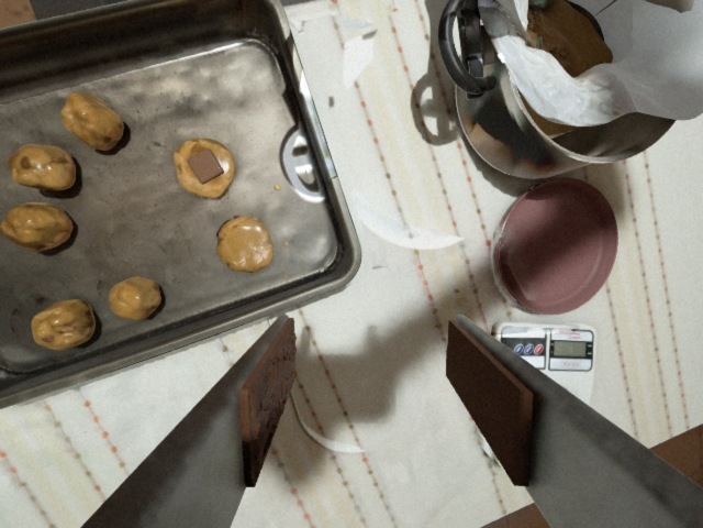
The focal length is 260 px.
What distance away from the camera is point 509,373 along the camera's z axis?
67 millimetres

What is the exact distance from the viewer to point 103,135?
24.8cm

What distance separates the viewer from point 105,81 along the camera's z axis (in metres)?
0.263

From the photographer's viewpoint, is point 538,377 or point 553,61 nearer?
point 538,377

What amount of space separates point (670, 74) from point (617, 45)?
7.9cm

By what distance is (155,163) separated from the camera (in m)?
0.278

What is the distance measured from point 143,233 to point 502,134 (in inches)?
15.76

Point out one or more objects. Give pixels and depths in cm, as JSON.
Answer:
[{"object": "plain flat tan dough disc", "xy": [254, 245], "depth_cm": 29.6}, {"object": "mauve dish", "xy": [536, 261], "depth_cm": 36.1}, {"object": "tan dough ball", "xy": [86, 114], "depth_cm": 23.4}]

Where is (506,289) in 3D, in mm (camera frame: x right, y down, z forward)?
(205, 34, 345)

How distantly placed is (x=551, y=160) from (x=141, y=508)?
0.367 metres

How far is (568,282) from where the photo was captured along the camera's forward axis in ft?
1.224

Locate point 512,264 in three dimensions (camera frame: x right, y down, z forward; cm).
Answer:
(21.9, 0.1, 35.6)

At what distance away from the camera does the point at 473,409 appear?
0.083 metres

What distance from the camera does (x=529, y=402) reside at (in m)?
0.059

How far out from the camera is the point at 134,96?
268mm

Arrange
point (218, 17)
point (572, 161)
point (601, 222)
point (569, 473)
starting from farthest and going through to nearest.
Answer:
point (601, 222)
point (572, 161)
point (218, 17)
point (569, 473)

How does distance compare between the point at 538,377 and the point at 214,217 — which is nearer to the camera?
the point at 538,377

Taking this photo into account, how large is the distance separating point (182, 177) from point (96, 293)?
0.158 meters
